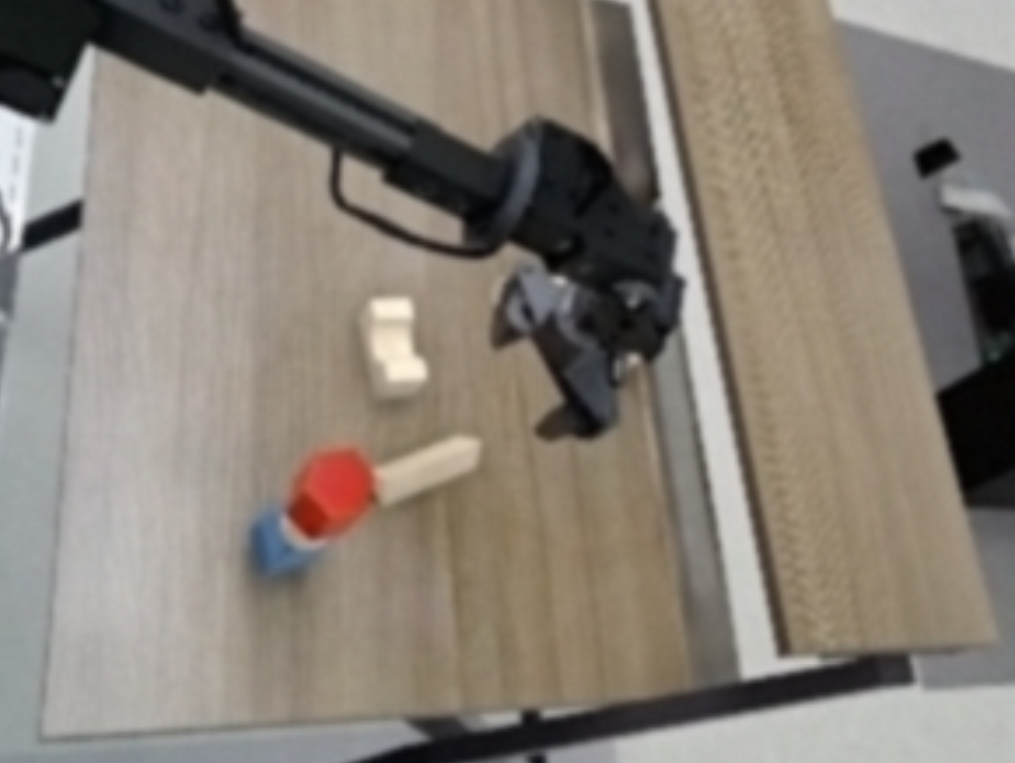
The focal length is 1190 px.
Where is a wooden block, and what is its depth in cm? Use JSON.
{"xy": [386, 327], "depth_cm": 81.5}
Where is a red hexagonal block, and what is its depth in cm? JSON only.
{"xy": [334, 505], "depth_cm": 62.6}
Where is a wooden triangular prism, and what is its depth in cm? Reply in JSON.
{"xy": [407, 470], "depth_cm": 77.3}
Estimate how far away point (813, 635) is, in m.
0.737
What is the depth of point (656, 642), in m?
0.831
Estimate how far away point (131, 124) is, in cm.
81.3
